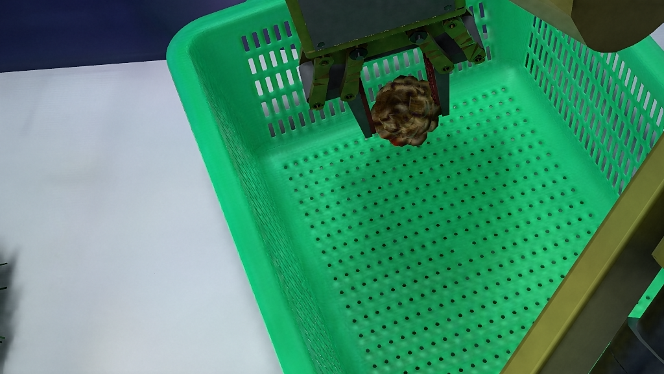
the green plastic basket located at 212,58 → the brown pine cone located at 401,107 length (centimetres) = 12.8
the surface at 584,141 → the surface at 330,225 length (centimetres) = 17.2
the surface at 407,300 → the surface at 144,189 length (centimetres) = 21.3
